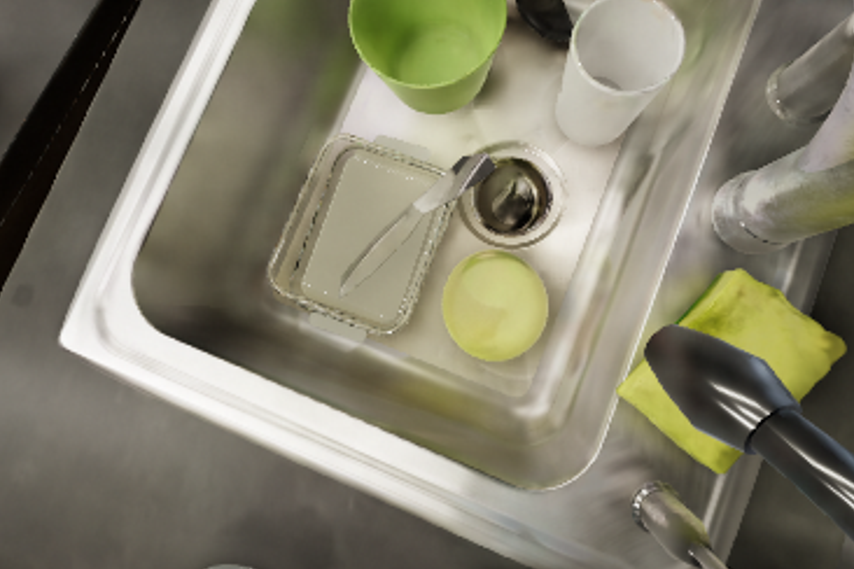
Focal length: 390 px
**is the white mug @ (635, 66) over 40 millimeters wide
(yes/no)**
Yes.

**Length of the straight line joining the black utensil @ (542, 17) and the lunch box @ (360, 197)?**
Approximately 276 millimeters.

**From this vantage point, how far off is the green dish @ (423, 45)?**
It's about 428 millimeters away.

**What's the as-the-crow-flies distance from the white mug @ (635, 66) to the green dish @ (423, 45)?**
224 millimeters

